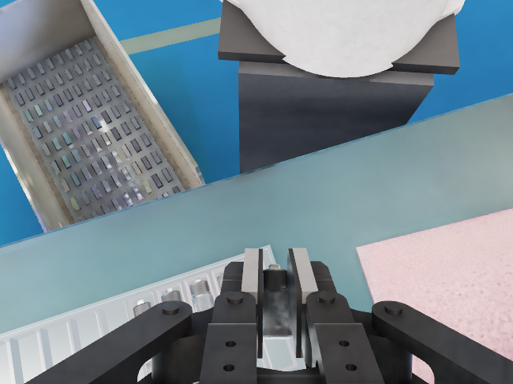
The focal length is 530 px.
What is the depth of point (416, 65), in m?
0.37
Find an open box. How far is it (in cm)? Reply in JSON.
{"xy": [19, 34], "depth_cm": 78.1}
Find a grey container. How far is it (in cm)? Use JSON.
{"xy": [105, 151], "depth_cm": 79.4}
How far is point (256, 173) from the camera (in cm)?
34.5
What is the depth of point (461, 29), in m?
1.29
